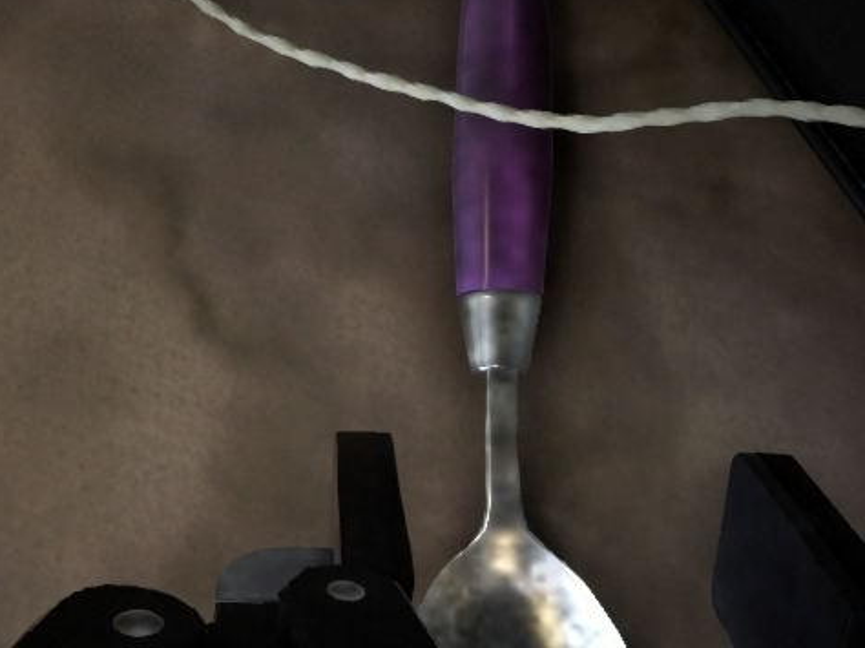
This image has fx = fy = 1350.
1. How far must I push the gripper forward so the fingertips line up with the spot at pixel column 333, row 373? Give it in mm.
42
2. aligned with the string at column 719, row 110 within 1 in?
Nope.
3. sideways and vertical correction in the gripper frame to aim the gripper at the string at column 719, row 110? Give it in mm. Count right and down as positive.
(22, -47)
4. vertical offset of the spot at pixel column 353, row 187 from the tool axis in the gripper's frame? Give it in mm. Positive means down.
-29
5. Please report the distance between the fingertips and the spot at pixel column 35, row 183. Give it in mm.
97
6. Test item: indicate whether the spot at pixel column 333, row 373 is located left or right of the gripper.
left
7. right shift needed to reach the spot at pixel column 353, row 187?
Nope.
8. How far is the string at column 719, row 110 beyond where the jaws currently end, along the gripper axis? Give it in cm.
1.9
